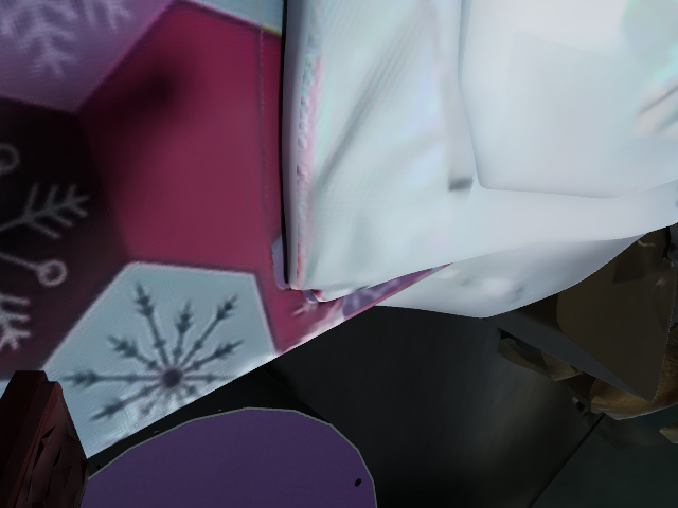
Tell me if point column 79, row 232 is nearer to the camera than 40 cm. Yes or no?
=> yes
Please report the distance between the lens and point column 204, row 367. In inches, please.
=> It's roughly 12.2 in from the lens.
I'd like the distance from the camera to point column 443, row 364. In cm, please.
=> 153.4 cm, roughly.
